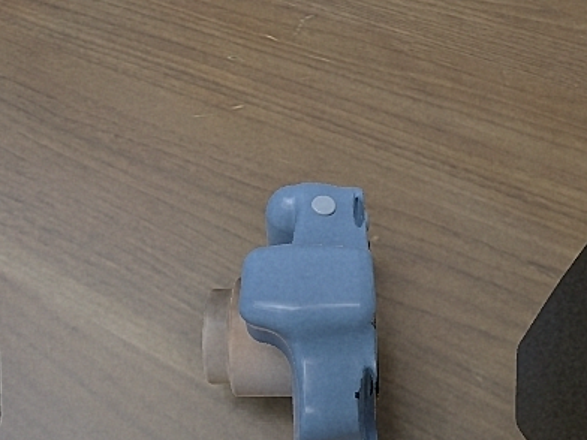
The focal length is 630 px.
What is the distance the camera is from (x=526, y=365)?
87mm

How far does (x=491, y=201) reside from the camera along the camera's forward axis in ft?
0.835

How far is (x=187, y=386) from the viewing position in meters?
0.213

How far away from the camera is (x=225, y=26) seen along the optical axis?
0.326m

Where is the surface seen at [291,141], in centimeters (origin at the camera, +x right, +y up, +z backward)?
(-0.1, 3.5, -27.6)

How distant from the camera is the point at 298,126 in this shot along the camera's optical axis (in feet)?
0.924

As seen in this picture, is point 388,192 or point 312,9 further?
point 312,9

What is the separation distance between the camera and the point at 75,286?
0.236m

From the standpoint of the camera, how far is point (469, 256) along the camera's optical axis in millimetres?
239

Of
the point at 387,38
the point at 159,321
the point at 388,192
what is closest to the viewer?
the point at 159,321

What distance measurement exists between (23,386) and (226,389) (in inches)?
2.64

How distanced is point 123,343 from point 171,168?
80 mm

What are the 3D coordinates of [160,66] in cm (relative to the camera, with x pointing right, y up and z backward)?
(-6.5, 7.6, -30.8)

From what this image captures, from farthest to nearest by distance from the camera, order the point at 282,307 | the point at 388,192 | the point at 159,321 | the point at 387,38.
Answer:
the point at 387,38 → the point at 388,192 → the point at 159,321 → the point at 282,307

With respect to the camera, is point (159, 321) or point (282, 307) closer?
point (282, 307)

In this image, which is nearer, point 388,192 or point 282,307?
point 282,307

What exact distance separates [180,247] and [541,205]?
0.145 metres

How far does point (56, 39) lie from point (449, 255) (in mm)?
226

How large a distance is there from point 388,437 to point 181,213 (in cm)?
11.5

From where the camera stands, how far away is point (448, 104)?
0.946 feet

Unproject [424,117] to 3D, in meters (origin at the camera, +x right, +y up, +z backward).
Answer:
(0.060, 0.047, -0.283)

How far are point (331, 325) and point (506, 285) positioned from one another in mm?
98

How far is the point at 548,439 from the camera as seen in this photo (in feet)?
0.262
